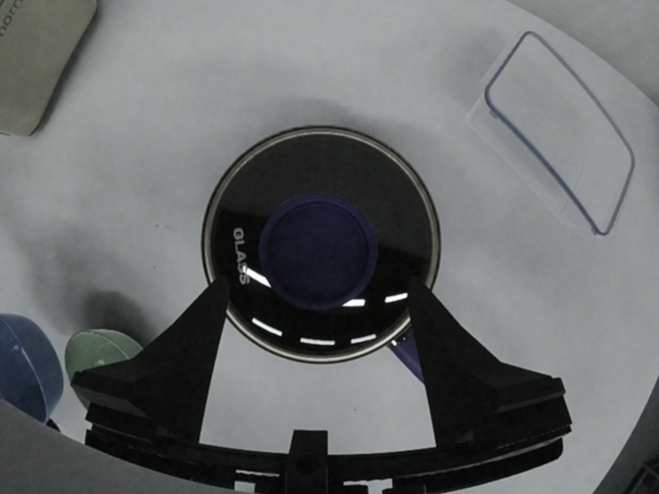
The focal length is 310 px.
**Question:** What is the depth separation between the spot at pixel (151, 385) and the spot at pixel (365, 4), the farther of the two in mm? Tell me briefly.
**Answer:** 198 millimetres more distance.

**Question:** What is the depth separation between the glass saucepan lid at (328, 217) and the spot at pixel (500, 28), the farther of the two in mm? Tell me briefly.
**Answer:** 121 millimetres more distance.

**Question:** What is the depth separation between the spot at pixel (176, 481) and the spot at pixel (579, 12), the farther of the two in mm? Tell me briefly.
**Answer:** 206 millimetres more distance.

**Question:** What is the depth separation between the spot at pixel (409, 288) and the spot at pixel (369, 387), the farther of the two in mm? Tell me briefly.
**Answer:** 171 millimetres more distance.

**Question:** Please compute the straight-line distance between the spot at pixel (409, 288) and the glass saucepan lid at (328, 217). In mm, please. Answer in a sentence.
**Answer:** It comes to 55 millimetres.

